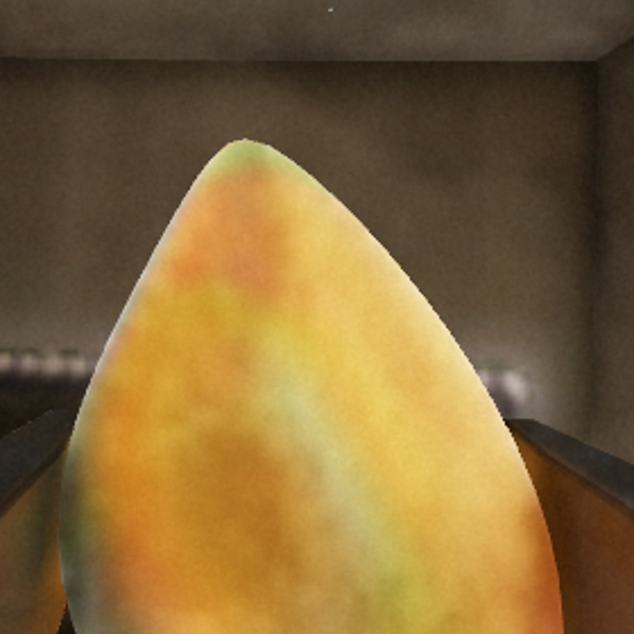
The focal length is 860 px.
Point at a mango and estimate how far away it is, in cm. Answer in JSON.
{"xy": [252, 555], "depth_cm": 7.3}
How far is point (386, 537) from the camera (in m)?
0.074
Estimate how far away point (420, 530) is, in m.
0.075
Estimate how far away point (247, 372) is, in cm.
8.2
